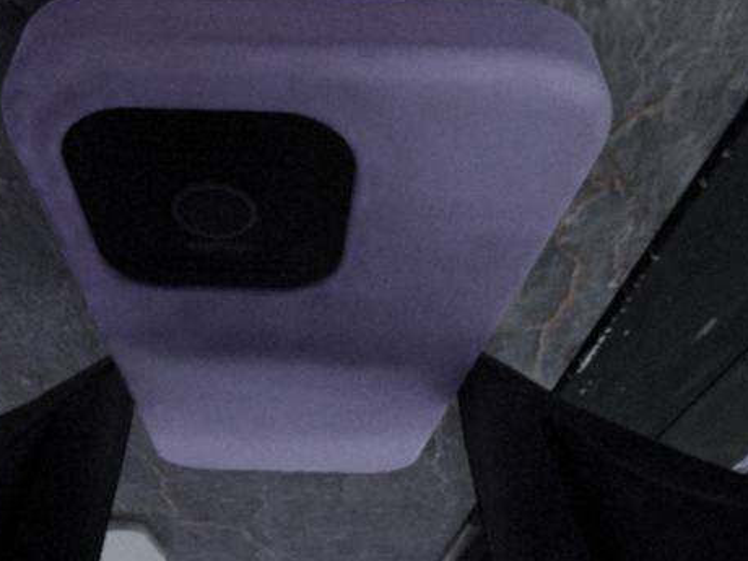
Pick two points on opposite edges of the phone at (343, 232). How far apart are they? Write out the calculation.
Physical size ≈ 7.2 cm
Edges: (50, 224), (547, 239)
Size in the image = √((547 - 50)² + (239 - 224)²) = 497 px
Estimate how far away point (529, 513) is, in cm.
10.7
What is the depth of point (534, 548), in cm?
10.5
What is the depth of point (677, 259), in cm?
21.9
